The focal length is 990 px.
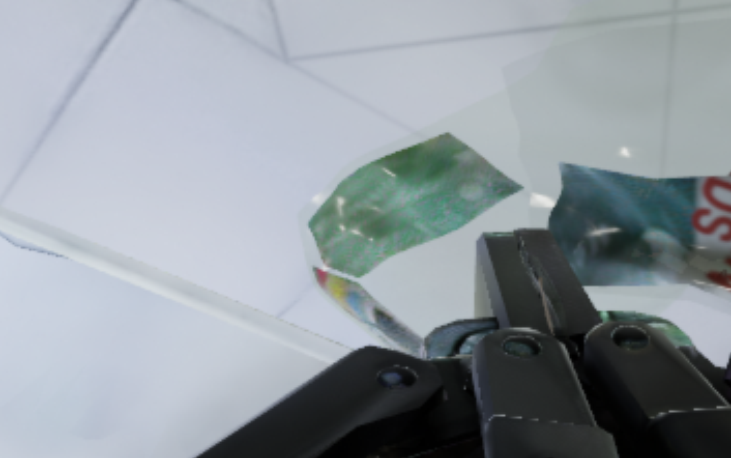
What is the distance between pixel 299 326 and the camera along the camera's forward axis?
37.1cm

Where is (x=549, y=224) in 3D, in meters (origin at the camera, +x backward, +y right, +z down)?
(-0.175, 0.032, -0.001)

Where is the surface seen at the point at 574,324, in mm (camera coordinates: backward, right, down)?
(-140, 29, 13)

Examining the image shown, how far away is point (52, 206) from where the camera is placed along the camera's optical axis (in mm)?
321

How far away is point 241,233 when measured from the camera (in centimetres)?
33.2

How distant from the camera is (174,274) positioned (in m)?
0.348

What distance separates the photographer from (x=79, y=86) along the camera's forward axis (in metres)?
0.283

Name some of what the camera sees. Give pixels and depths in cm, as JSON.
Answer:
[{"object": "crumpled packaging", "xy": [649, 139], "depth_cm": 15.1}]

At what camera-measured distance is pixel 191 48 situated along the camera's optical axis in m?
0.273

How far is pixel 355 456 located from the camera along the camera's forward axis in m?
0.116

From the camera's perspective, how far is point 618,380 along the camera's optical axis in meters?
0.121
